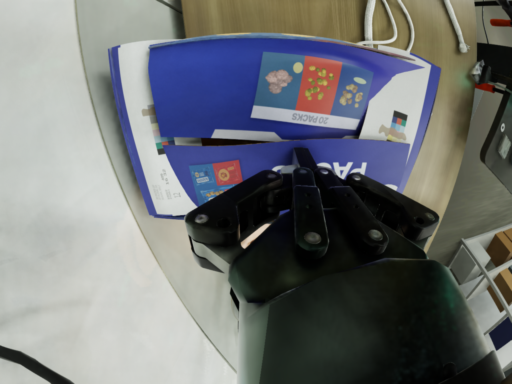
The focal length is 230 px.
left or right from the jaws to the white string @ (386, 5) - right
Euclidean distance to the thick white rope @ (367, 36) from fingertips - 30.3cm
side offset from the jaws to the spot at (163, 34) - 17.8cm to the left
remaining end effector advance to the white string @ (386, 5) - 23.2cm
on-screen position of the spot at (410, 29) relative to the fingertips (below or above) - above
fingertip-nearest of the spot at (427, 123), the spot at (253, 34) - the spot at (253, 34)
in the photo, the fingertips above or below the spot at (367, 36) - below
